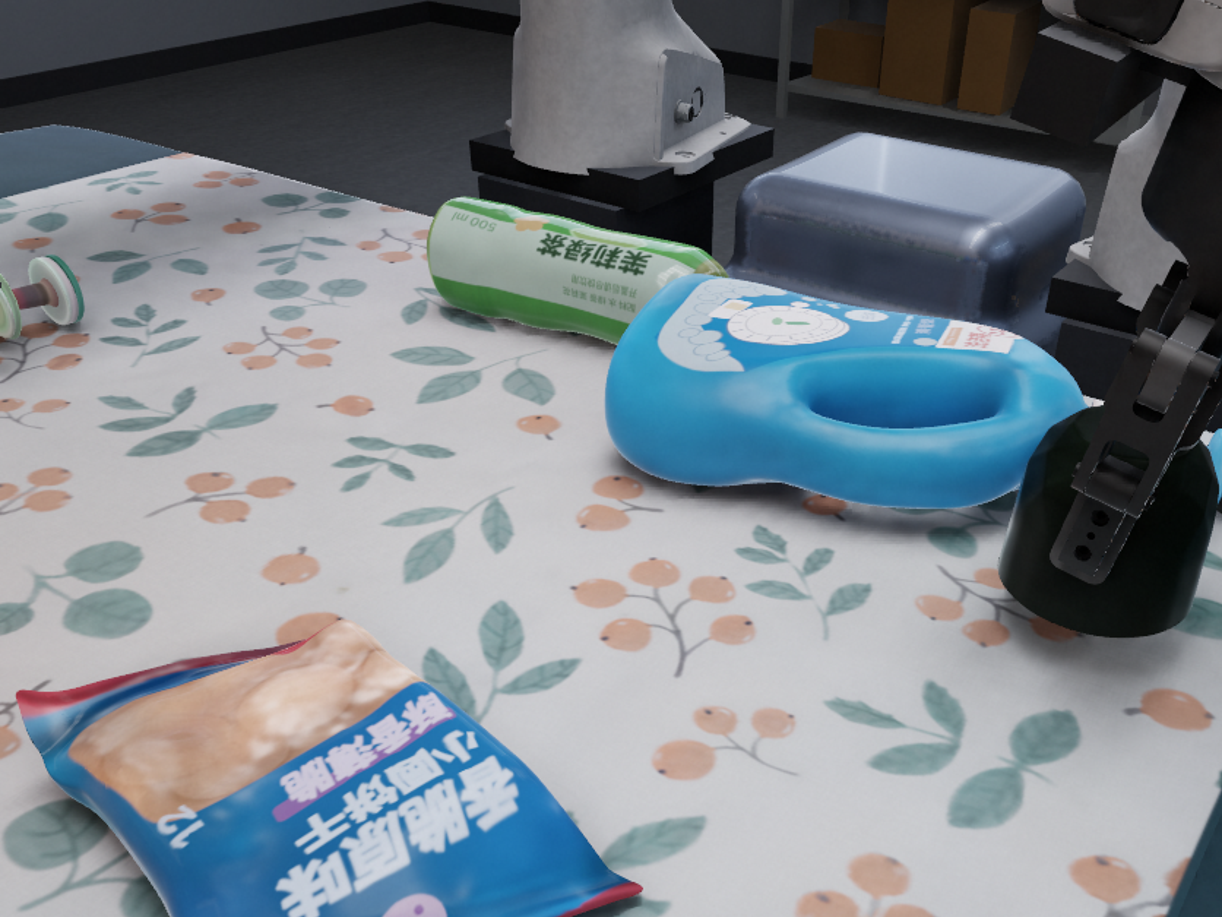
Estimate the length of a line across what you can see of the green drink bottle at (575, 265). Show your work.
True size ≈ 6.3 cm
Edge pixels: (561, 330), (585, 224)
Size in the image = √((585 − 561)² + (330 − 224)²) = 109 px
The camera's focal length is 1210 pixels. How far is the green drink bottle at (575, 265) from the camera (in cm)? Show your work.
Depth = focal length × true size ÷ size in the image = 1210 × 6.3 ÷ 109 = 69.9 cm
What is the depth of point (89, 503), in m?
0.555
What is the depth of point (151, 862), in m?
0.358
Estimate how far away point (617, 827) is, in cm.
40.7
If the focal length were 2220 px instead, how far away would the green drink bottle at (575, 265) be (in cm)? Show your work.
Depth = focal length × true size ÷ size in the image = 2220 × 6.3 ÷ 109 = 128.3 cm
